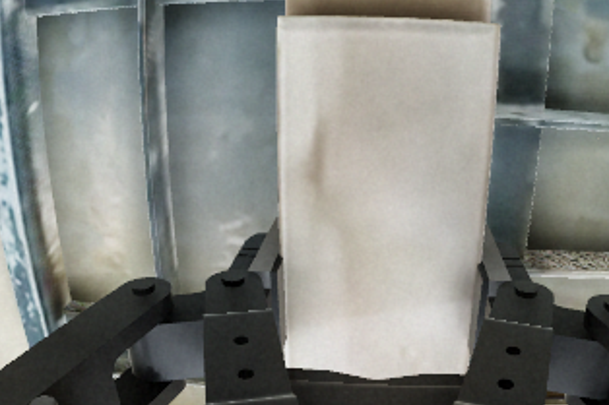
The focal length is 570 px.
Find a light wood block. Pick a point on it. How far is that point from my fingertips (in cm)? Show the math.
Where the fingertips would meet: at (380, 259), depth: about 15.6 cm
Light wood block: at (425, 88), depth: about 11.6 cm
Forward = object depth - fingertip depth = 11.6 - 15.6 = -4.0 cm
Right of the fingertips: about 0.9 cm
Down from the fingertips: about -3.8 cm
Straight-line distance = sqrt(forward^2 + right^2 + down^2) = sqrt((-4.0)^2 + 0.9^2 + (-3.8)^2) = 5.6 cm
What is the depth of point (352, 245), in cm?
12.8
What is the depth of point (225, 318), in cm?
9.2
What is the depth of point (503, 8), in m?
0.151
